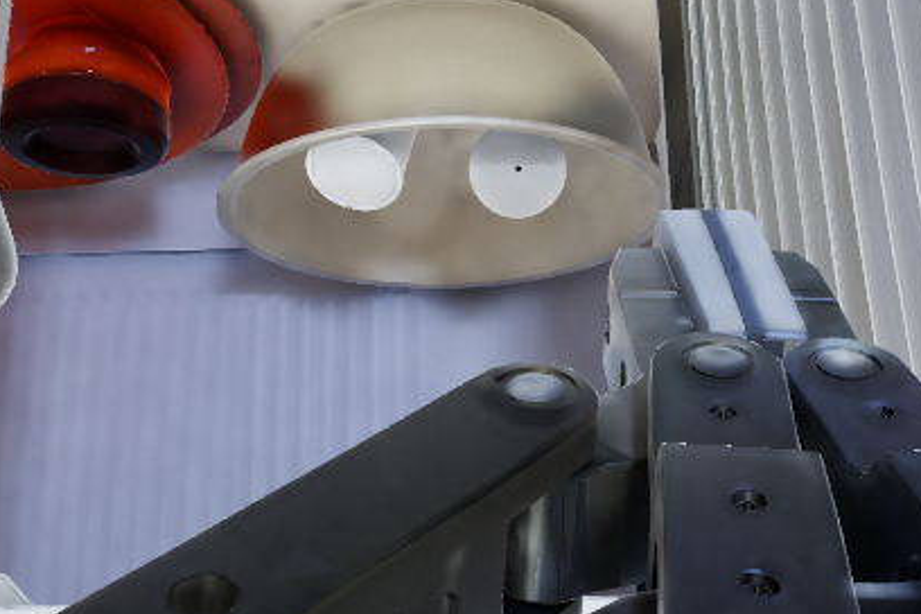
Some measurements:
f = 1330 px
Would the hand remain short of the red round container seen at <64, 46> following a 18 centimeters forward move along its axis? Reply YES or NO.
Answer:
YES
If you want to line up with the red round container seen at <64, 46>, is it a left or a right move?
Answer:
left
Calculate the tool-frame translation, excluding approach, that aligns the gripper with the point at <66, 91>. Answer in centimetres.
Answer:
left 16.9 / down 7.1
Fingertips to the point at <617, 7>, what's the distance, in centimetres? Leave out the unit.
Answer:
37.6
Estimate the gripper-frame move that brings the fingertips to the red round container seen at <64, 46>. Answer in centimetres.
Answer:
left 17.2 / down 5.7 / forward 33.9
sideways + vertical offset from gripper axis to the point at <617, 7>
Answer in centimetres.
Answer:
right 4.1 / down 5.1
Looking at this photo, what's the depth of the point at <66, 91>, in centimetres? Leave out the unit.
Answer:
49.3
